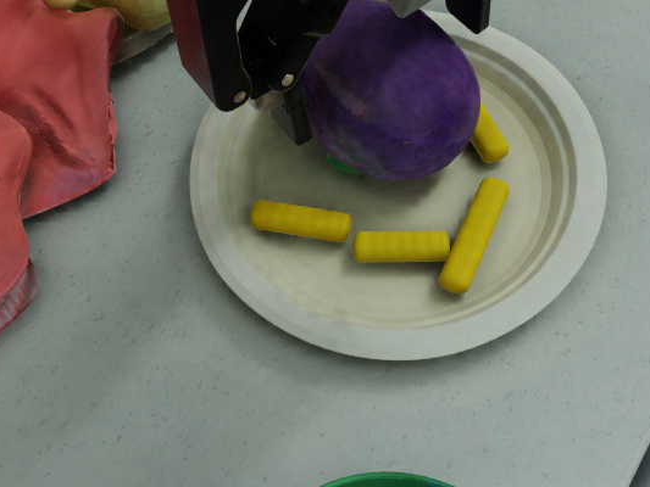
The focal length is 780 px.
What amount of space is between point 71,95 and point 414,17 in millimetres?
158

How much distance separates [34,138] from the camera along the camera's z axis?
0.345 m

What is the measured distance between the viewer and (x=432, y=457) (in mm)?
286

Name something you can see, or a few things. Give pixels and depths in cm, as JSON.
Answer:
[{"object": "yellow toy chip", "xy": [277, 216], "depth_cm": 32.6}]

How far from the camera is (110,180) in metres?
0.357

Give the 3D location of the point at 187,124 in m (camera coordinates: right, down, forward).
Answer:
(-0.065, -0.056, 0.370)

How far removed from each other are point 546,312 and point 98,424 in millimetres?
181

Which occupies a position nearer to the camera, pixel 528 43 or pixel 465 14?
pixel 465 14

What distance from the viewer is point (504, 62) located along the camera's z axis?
0.359m

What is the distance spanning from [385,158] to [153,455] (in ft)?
0.478

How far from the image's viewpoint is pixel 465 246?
0.313 metres

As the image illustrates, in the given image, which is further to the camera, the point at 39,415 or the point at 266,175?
the point at 266,175

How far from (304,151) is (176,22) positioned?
0.114 m

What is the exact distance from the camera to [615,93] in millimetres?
361

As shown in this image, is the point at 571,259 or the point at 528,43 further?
the point at 528,43

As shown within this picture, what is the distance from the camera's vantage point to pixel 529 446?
28.6 cm

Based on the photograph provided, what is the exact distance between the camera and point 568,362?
300 millimetres

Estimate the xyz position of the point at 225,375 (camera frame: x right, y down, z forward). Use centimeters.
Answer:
(-3.9, 5.2, 30.7)
